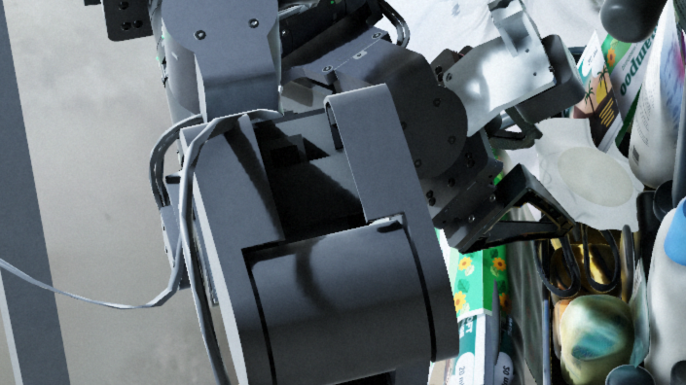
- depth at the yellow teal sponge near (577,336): 1.95 m
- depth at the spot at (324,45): 1.87 m
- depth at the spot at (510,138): 2.03 m
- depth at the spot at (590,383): 1.97 m
